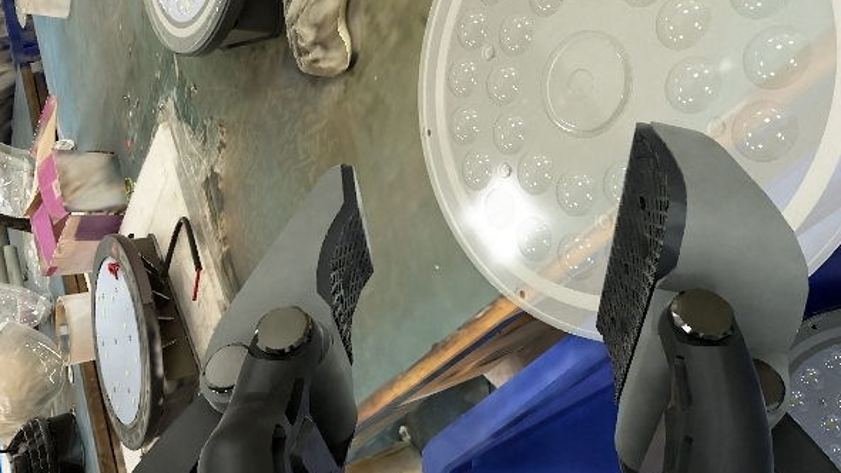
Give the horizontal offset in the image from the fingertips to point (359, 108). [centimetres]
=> That's 7.2 cm left.
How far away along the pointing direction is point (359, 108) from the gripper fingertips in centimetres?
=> 17.1 cm from the fingertips.
